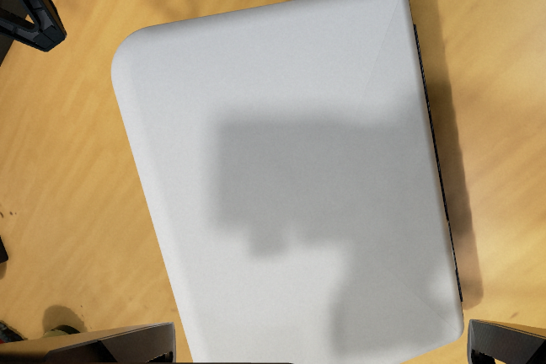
point [511, 119] along-axis offset from the fingertips: 22 cm.
TCP to point [333, 230] along tool axis: 18 cm.
TCP advance needed to reach point [205, 355]: 15 cm.
side shift to align with point [511, 119]: Right 14 cm.
point [205, 355] left/right from fingers: Left 8 cm.
